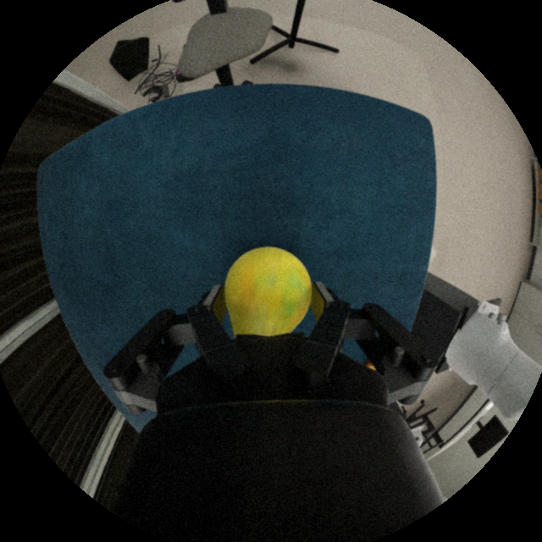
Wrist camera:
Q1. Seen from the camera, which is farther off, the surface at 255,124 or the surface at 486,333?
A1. The surface at 486,333.

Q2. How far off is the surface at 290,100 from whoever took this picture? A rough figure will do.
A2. 15cm.

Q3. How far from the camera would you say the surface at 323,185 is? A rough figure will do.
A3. 18cm.

